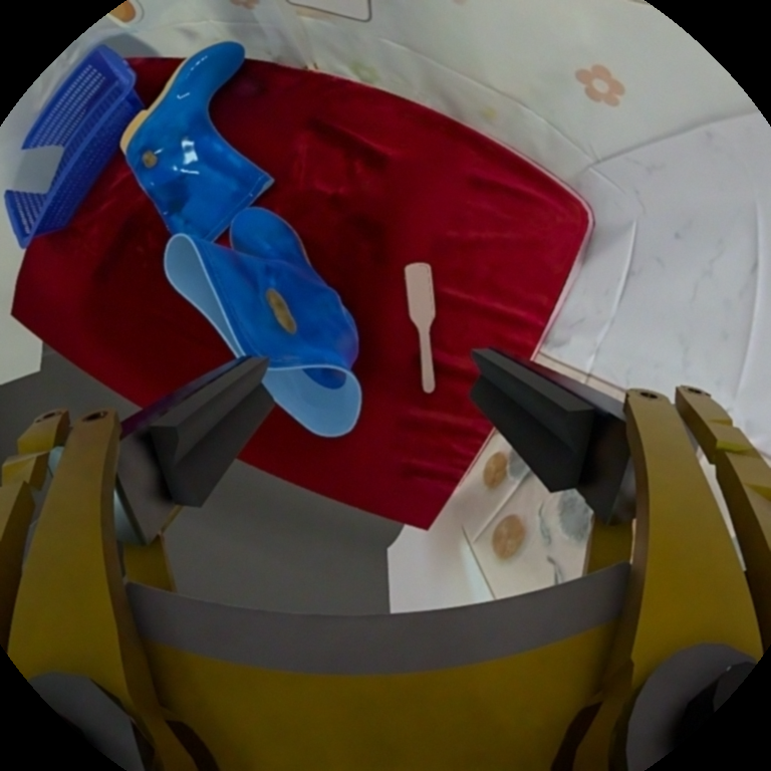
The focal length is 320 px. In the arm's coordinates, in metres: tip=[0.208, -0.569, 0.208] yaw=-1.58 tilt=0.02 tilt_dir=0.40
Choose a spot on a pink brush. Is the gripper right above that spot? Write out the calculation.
Pink brush: at (426, 311)
Going straight down, the gripper lands at: (372, 320)
Error right in the image ~ 0.071 m
Error up in the image ~ 0.012 m
Image right, in the arm's axes = (cos(yaw), sin(yaw)) = (cos(-1.58), sin(-1.58)) = (-0.009, -1.000)
Image up, in the arm's axes = (-sin(yaw), cos(yaw)) = (1.000, -0.009)
Move = error right * image right + error up * image up = 0.071 * (-0.009, -1.000) + 0.012 * (1.000, -0.009) = (0.011, -0.071) m
New position = tip + move = (0.208, -0.569) + (0.011, -0.071) = (0.219, -0.640) m
Length of the move = sqrt(0.011**2 + (-0.071)**2) = 0.072 m
Lined up (within 0.02 m)? 0.072 >= 0.02, so no
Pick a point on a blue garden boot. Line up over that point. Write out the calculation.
Blue garden boot: at (243, 272)
Going straight down, the gripper lands at: (372, 320)
Error right in the image ~ -0.092 m
Error up in the image ~ 0.055 m
Image right, in the arm's axes = (cos(yaw), sin(yaw)) = (cos(-1.58), sin(-1.58)) = (-0.009, -1.000)
Image up, in the arm's axes = (-sin(yaw), cos(yaw)) = (1.000, -0.009)
Move = error right * image right + error up * image up = -0.092 * (-0.009, -1.000) + 0.055 * (1.000, -0.009) = (0.056, 0.092) m
New position = tip + move = (0.208, -0.569) + (0.056, 0.092) = (0.264, -0.477) m
Length of the move = sqrt(0.056**2 + 0.092**2) = 0.108 m
Already lined up (within 0.02 m)? 0.108 >= 0.02, so no
